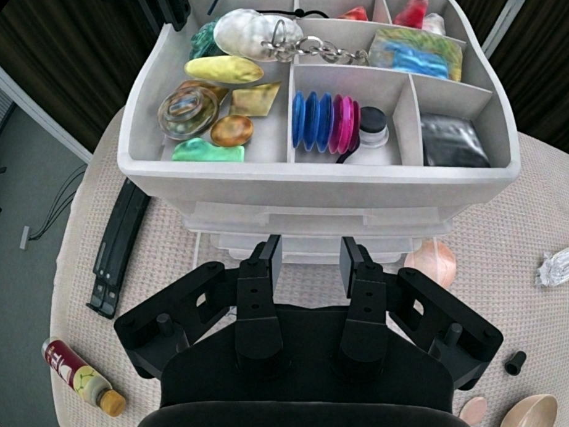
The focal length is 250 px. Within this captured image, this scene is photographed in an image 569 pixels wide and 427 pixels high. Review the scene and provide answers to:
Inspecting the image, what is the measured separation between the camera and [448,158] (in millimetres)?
104

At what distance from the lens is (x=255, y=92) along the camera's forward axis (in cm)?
12.4

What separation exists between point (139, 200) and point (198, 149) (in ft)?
0.902

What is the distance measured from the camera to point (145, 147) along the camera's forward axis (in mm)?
122

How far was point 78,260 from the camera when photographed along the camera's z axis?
1.065ft

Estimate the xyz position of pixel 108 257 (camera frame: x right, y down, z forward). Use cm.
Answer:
(-26.5, 6.3, 30.5)

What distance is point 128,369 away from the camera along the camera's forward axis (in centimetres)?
25.8

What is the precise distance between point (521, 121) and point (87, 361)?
1.337 metres

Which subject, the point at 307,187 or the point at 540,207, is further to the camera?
the point at 540,207

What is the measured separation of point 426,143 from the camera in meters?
0.108

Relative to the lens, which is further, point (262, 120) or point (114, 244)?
point (114, 244)

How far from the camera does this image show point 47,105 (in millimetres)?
396

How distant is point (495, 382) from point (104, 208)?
0.679 meters

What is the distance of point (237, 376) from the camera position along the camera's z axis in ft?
0.174

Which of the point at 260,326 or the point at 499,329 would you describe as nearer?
the point at 260,326

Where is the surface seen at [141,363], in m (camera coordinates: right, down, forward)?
(-0.050, 0.051, 0.064)

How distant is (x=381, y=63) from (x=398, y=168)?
2.99 inches
